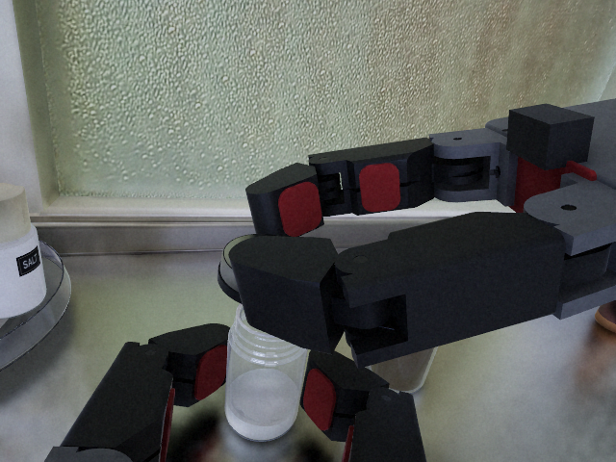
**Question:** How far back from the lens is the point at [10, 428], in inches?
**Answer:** ~10.4 inches

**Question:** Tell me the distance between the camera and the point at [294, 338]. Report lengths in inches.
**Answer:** ~7.1 inches

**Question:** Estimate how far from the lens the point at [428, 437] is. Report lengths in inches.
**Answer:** ~12.1 inches

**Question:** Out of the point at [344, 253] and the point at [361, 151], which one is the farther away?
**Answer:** the point at [361, 151]

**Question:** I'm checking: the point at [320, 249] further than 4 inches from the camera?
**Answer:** yes

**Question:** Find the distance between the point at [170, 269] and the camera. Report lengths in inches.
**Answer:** ~17.7 inches

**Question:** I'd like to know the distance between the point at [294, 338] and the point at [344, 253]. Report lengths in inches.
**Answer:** ~1.8 inches

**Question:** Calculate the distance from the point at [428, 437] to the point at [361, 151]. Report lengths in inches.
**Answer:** ~8.7 inches

